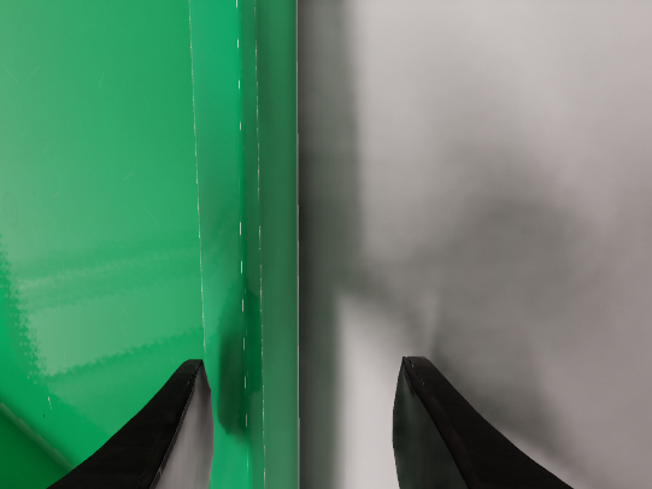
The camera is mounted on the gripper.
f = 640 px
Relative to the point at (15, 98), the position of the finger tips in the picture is lower.
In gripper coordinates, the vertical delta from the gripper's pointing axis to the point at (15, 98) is 2.8 centimetres up.
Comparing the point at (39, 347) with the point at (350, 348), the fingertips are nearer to the point at (350, 348).
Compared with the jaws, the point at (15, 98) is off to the left.
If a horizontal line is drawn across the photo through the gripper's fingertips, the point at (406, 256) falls above it.
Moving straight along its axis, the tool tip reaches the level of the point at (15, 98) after 14.6 centimetres.
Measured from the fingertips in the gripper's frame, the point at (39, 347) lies 11.4 centimetres left, 7.4 centimetres down and 13.2 centimetres forward.
